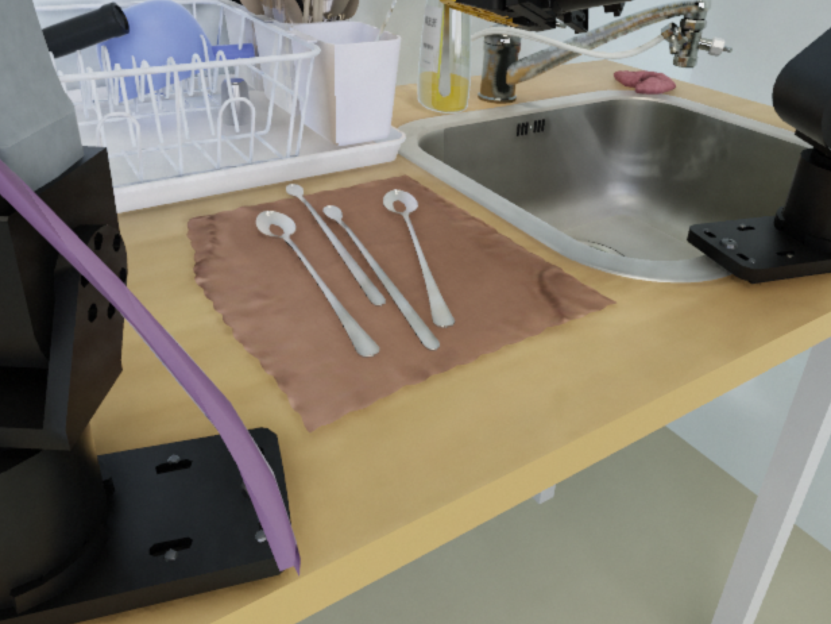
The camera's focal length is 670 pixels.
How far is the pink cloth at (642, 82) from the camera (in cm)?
88.1
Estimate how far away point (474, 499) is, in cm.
30.0
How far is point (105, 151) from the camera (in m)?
0.24
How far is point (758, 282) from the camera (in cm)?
46.9
